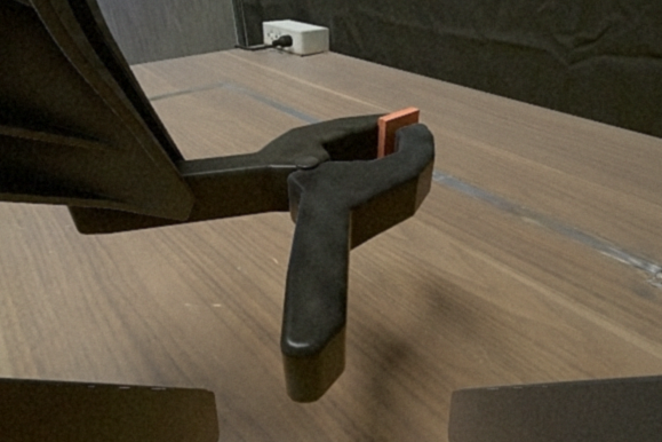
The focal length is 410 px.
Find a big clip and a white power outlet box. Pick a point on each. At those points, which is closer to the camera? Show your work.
Big clip: pixel (320, 181), depth: about 15.9 cm
White power outlet box: pixel (290, 39), depth: about 80.9 cm
Compare the depths: 15.9 < 80.9
Closer to the camera: big clip
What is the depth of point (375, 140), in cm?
21.0
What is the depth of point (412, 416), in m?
0.20
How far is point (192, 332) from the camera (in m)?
0.24
